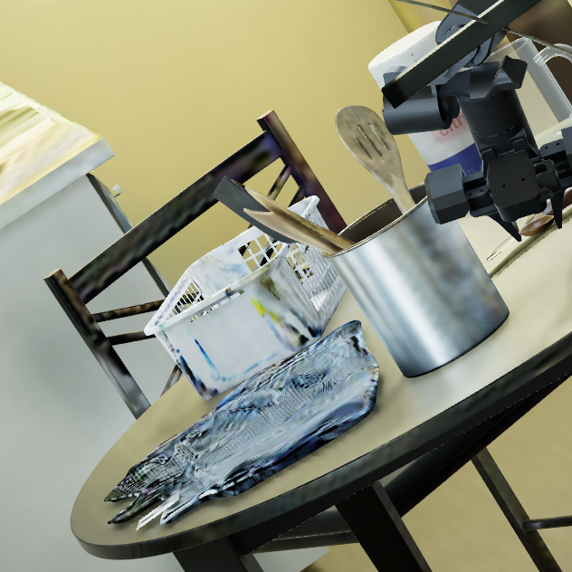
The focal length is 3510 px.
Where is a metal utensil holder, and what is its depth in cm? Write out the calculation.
Position in the image: (405, 296)
Edge pixels: (366, 317), (471, 245)
Apparent span = √((471 - 366)² + (317 - 245)²) = 127 px
True span ≈ 13.2 cm
Depth = focal length × true span / apparent span = 3510 × 13.2 / 127 = 364.8 cm
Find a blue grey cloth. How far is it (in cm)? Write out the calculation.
Position in the image: (259, 411)
Edge pixels: (134, 498), (375, 360)
Apparent span = √((375 - 134)² + (498 - 360)²) = 278 px
True span ≈ 31.1 cm
Depth = focal length × true span / apparent span = 3510 × 31.1 / 278 = 392.7 cm
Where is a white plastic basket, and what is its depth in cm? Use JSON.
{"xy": [239, 317], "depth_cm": 409.7}
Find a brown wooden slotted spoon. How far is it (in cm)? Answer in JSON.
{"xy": [370, 156], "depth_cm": 370.9}
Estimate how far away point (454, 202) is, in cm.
351.5
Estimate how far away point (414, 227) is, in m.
3.597
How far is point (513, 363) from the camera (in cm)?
348.2
